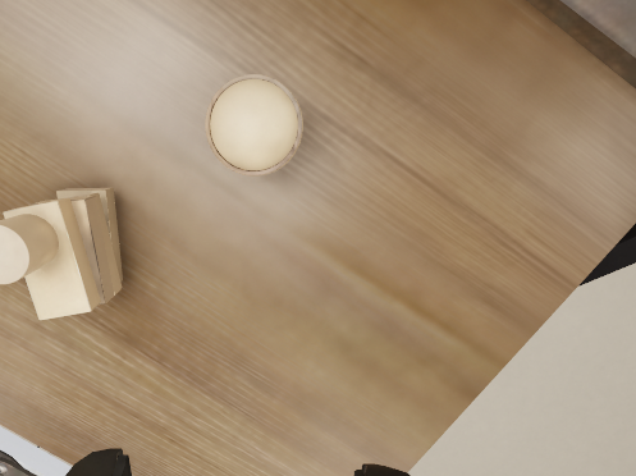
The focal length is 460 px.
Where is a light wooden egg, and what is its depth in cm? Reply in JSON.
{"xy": [266, 117], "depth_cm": 20.2}
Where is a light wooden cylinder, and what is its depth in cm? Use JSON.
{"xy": [14, 260], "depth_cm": 20.8}
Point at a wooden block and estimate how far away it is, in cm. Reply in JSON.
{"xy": [54, 294], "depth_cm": 24.5}
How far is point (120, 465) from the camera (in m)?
0.10
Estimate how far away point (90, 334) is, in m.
0.32
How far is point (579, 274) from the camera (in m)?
0.29
